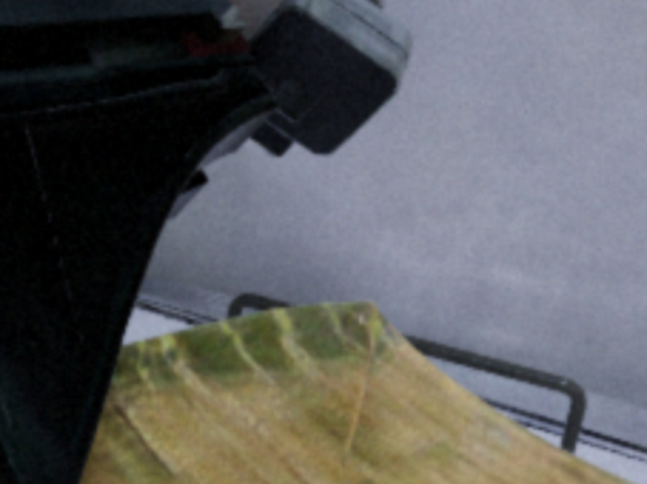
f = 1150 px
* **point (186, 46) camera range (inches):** 11.0
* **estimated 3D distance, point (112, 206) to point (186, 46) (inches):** 1.8
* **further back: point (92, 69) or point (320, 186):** point (320, 186)
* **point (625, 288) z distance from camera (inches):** 31.7
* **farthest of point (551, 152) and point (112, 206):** point (551, 152)
